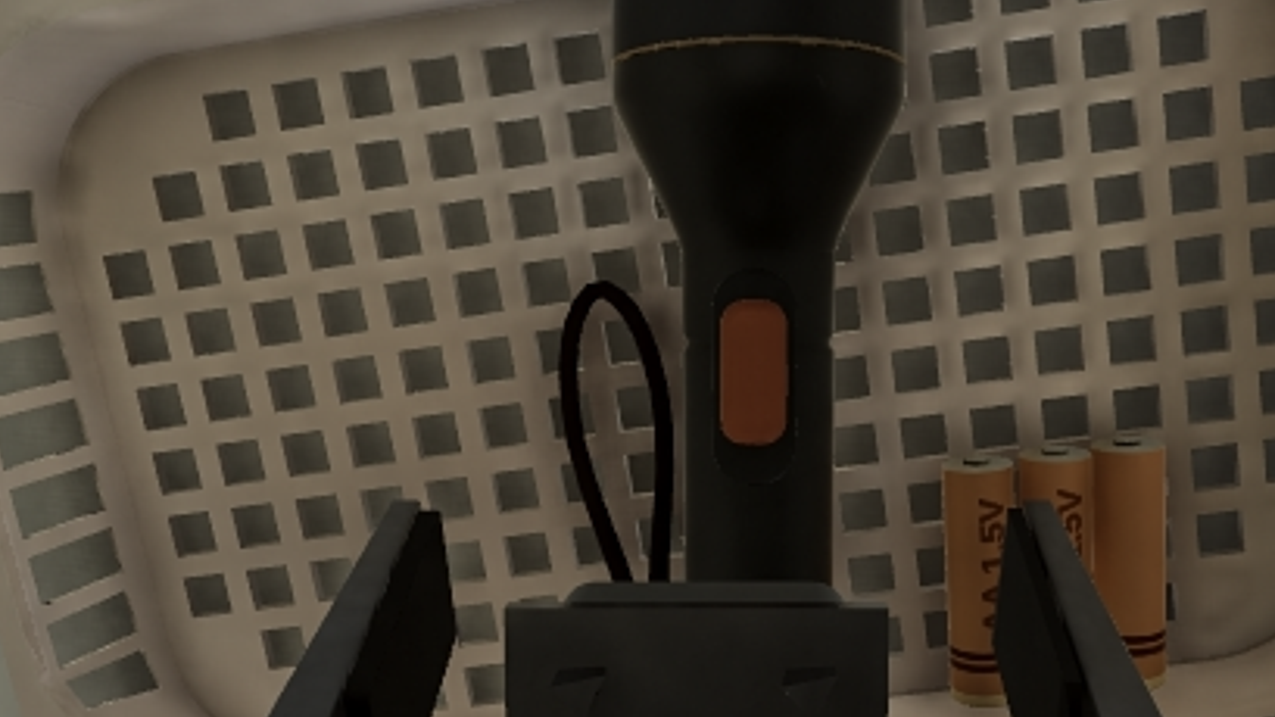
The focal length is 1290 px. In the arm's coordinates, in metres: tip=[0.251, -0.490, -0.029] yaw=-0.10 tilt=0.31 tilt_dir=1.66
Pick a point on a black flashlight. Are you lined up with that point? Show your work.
Black flashlight: pixel (749, 1)
Where the gripper would land: (735, 518)
Offset right in the picture ≈ 0.003 m
Offset up in the picture ≈ 0.084 m
Picture right, in the arm's axes = (cos(yaw), sin(yaw)) = (cos(-0.10), sin(-0.10)) = (0.995, -0.100)
Picture up, in the arm's axes = (-sin(yaw), cos(yaw)) = (0.100, 0.995)
Move = offset right · picture right + offset up · picture up = 0.003 · (0.995, -0.100) + 0.084 · (0.100, 0.995) = (0.011, 0.083) m
Target = tip + move = (0.251, -0.490) + (0.011, 0.083) = (0.262, -0.407) m
Length of the move = √(0.011² + 0.083²) = 0.084 m
Lined up (within 0.02 m)? 0.084 ≥ 0.02, so no
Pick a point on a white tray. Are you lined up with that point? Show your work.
White tray: pixel (110, 91)
Where the gripper would land: (735, 518)
Offset right in the picture ≈ -0.128 m
Offset up in the picture ≈ 0.074 m
Picture right, in the arm's axes = (cos(yaw), sin(yaw)) = (cos(-0.10), sin(-0.10)) = (0.995, -0.100)
Picture up, in the arm's axes = (-sin(yaw), cos(yaw)) = (0.100, 0.995)
Move = offset right · picture right + offset up · picture up = -0.128 · (0.995, -0.100) + 0.074 · (0.100, 0.995) = (-0.120, 0.086) m
Target = tip + move = (0.251, -0.490) + (-0.120, 0.086) = (0.131, -0.404) m
Length of the move = √((-0.120)² + 0.086²) = 0.148 m
Lined up (within 0.02 m)? 0.148 ≥ 0.02, so no
